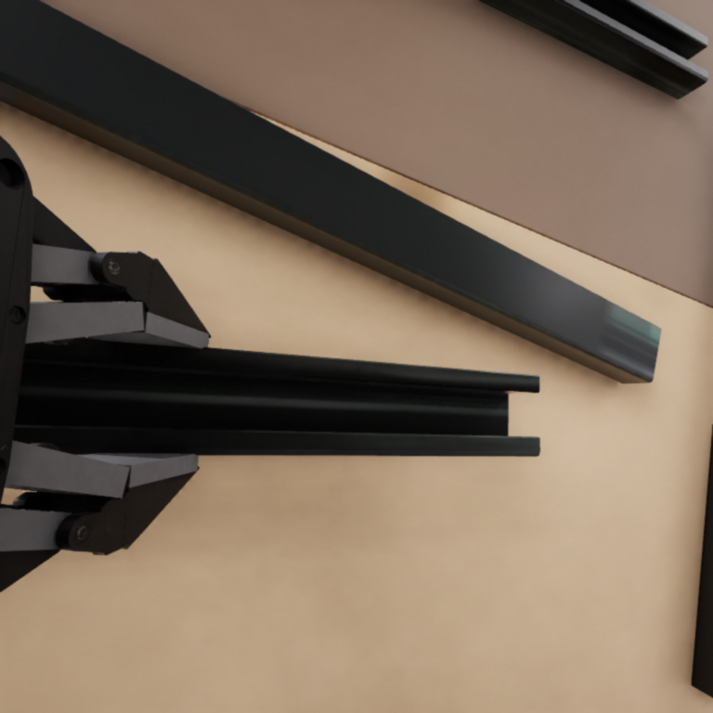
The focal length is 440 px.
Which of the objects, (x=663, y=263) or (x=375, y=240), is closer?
(x=375, y=240)

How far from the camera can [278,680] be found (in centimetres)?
21.0

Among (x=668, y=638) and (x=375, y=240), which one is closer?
(x=375, y=240)

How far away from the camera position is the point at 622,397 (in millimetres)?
306

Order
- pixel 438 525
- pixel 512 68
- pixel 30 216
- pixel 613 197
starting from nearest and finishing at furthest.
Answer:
pixel 30 216 < pixel 438 525 < pixel 512 68 < pixel 613 197

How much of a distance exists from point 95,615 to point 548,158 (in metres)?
0.364

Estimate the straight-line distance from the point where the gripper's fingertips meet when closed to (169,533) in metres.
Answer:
0.077

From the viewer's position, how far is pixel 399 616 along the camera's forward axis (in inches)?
9.23

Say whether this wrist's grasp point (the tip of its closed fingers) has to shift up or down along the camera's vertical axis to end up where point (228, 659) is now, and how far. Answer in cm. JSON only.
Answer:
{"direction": "down", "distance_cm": 12.4}

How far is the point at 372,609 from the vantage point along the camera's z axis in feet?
0.754

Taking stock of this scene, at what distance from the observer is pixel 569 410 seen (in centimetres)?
28.8

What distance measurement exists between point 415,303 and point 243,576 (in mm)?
168

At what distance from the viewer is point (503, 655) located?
255 millimetres

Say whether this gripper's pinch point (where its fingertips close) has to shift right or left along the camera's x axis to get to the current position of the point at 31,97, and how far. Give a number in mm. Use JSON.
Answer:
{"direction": "left", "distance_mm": 63}

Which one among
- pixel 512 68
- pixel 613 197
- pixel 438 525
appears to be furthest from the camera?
pixel 613 197

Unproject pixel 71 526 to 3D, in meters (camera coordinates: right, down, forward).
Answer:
(-0.066, 0.039, 0.101)

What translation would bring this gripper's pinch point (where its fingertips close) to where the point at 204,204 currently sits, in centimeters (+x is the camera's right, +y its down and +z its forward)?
(-0.7, -9.1, 5.7)

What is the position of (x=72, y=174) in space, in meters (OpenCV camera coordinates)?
(-0.128, -0.082, 0.199)

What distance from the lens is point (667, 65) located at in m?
0.325

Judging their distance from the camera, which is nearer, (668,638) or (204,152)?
(204,152)

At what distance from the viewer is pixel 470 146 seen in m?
0.279

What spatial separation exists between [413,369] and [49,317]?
0.129 meters

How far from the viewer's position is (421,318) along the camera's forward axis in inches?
10.05

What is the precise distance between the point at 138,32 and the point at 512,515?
32.7 cm

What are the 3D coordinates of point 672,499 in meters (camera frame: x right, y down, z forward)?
(0.226, 0.102, 0.315)

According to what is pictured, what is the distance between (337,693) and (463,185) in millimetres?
291

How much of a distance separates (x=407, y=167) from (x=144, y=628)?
271 millimetres
